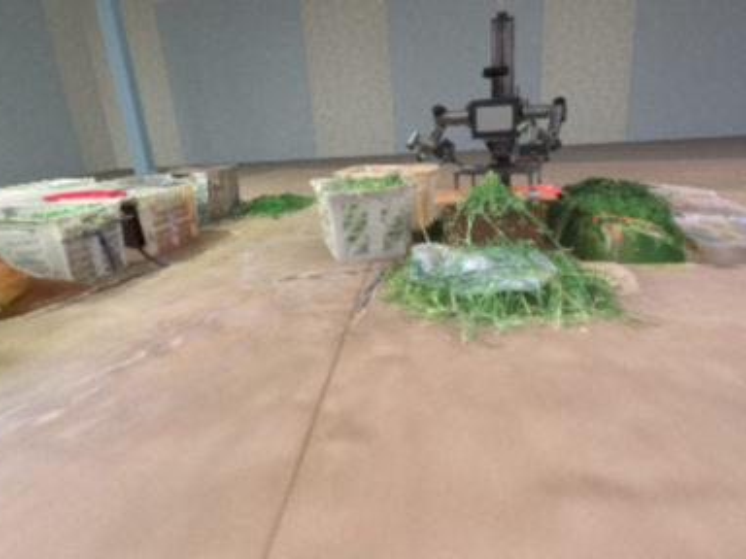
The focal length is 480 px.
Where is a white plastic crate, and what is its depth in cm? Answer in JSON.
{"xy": [401, 195], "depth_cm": 239.5}
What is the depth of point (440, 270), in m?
2.050
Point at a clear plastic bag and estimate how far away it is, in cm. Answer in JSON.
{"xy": [471, 264], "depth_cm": 196.6}
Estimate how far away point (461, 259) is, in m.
2.048
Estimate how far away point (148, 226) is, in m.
2.676
